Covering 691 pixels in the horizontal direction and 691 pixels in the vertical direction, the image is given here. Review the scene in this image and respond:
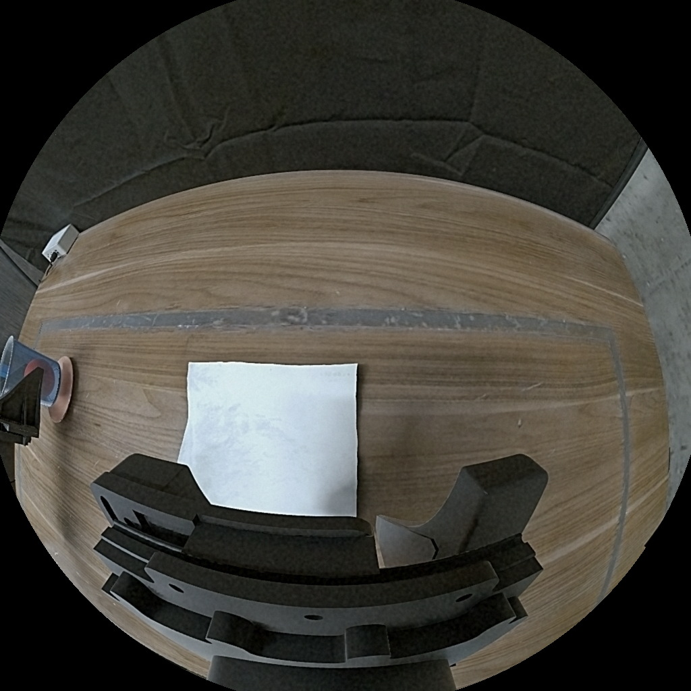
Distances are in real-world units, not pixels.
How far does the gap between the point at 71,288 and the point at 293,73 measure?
526 millimetres

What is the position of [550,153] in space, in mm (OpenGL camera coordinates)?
(344, 323, -226)

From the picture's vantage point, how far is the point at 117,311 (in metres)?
0.235

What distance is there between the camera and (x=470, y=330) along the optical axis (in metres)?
0.218

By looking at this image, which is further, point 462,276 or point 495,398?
point 462,276

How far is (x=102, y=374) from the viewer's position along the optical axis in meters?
0.203

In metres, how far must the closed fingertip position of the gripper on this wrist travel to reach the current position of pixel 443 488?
0.096

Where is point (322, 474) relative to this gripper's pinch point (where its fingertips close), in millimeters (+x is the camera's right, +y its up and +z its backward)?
(-10, 11, -43)

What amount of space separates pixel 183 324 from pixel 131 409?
0.111m

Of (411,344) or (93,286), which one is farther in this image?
(93,286)

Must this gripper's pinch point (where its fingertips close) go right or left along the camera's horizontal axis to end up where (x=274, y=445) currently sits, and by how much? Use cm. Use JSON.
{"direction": "left", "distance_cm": 4.9}

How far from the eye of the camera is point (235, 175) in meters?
0.319

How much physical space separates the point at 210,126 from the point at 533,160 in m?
0.509

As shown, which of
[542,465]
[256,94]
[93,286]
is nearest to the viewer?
[542,465]

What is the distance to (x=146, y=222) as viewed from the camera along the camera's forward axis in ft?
0.988

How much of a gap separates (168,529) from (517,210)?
1.573 feet

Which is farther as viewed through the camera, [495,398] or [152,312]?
[152,312]

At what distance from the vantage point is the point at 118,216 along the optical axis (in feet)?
1.076

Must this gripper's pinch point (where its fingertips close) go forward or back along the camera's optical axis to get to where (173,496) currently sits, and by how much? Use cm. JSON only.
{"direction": "back", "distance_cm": 9.5}

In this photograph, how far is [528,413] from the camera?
18.6 centimetres

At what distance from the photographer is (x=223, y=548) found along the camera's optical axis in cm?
2.5

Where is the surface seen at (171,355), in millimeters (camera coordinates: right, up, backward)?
(-178, -10, -212)

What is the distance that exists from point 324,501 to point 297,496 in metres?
0.021

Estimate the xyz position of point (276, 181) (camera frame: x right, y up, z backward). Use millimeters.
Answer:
(-104, 248, -311)

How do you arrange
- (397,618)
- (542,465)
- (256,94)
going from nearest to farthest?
(397,618), (542,465), (256,94)

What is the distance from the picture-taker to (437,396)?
0.196 metres

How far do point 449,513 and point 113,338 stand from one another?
1.207 ft
